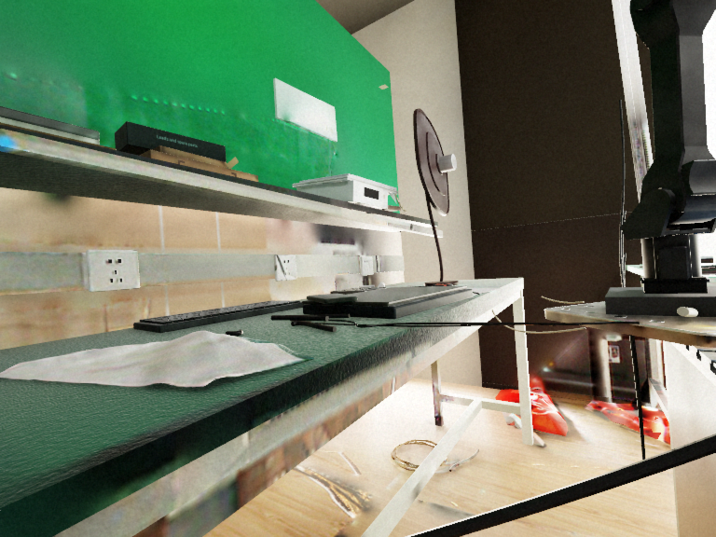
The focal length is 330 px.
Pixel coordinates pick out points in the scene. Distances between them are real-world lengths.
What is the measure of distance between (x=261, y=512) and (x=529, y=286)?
1817 millimetres

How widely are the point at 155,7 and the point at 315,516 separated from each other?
161.1 cm

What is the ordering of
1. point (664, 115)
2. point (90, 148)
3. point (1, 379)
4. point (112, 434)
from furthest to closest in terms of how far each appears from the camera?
point (90, 148) → point (664, 115) → point (1, 379) → point (112, 434)

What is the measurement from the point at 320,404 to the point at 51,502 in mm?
200

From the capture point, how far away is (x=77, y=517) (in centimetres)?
16.8

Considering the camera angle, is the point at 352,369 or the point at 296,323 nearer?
the point at 352,369

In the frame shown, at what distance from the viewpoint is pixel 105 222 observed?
2.433 feet

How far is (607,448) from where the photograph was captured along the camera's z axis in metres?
1.440

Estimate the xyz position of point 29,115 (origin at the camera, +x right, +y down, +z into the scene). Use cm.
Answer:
(-46.9, -21.9, 47.6)

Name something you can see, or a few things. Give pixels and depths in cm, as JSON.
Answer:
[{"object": "dark flat slab", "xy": [325, 300], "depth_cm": 63.3}, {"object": "keyboard", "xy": [199, 319], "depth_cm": 67.7}, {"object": "flat grey case", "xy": [57, 126], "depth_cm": 50.1}, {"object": "thin tan carton", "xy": [228, 166], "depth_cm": 72.9}]

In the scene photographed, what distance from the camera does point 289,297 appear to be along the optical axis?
3.917ft

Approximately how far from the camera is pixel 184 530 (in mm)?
222

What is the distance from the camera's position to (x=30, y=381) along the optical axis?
349mm

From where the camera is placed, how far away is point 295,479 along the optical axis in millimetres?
1381

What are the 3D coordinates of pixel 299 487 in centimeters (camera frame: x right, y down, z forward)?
(-23.2, 87.1, 133.1)

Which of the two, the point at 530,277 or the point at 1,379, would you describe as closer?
the point at 1,379

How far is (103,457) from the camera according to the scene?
0.183 metres

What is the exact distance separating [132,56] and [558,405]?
238.2cm
